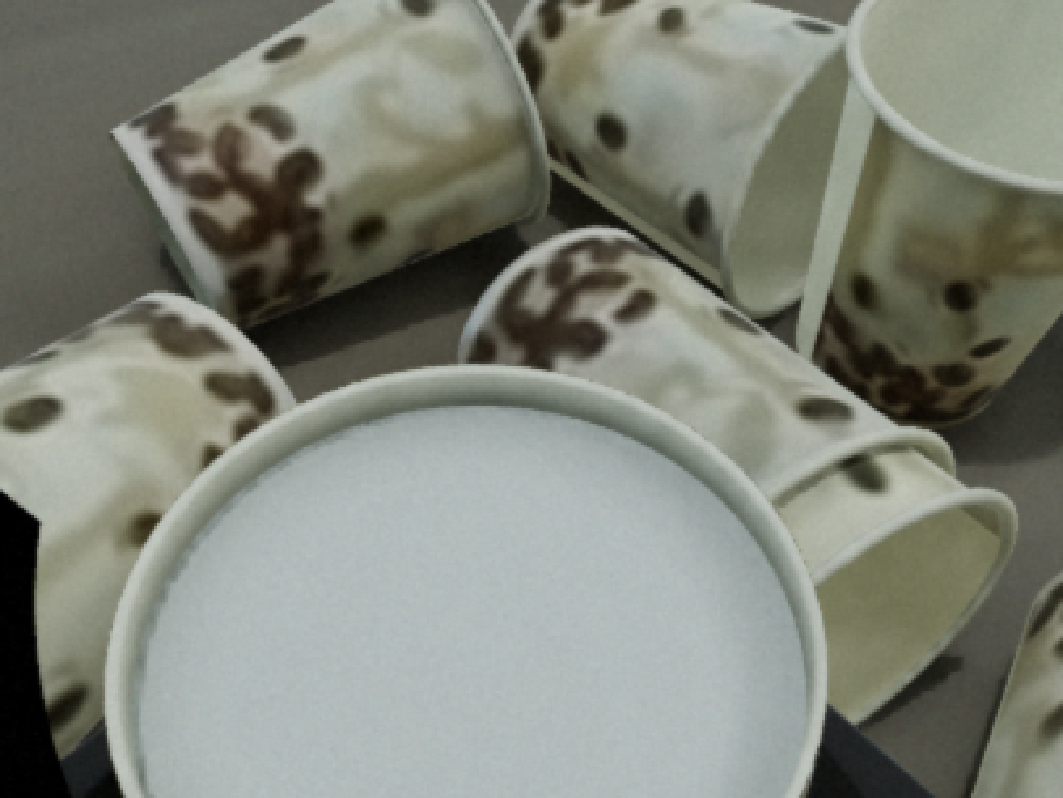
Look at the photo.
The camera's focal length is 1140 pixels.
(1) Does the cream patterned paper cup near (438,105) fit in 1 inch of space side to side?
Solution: no
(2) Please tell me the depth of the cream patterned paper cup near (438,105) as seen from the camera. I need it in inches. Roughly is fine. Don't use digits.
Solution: eleven inches
